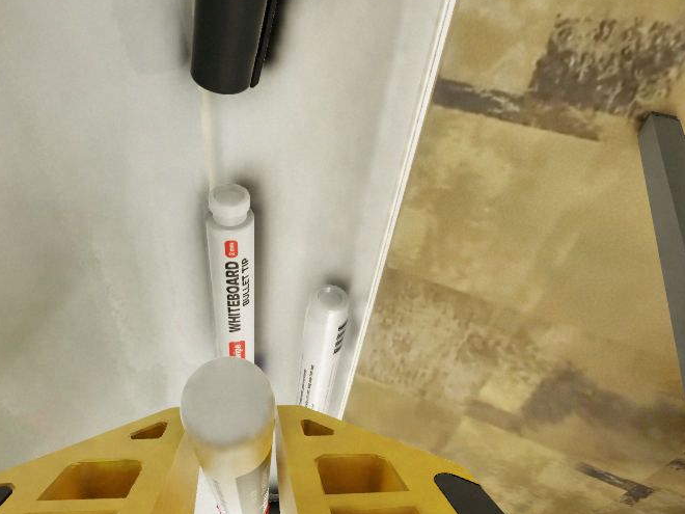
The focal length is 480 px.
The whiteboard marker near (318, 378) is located 9.4 cm from the end effector's fingertips.
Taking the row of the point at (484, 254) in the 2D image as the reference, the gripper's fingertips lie below it.
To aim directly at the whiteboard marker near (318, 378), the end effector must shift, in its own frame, down.
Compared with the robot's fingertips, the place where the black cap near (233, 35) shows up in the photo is higher.
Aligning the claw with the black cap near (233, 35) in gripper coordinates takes 0.1 cm right and 6.8 cm up.
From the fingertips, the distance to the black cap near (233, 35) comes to 8.5 cm.
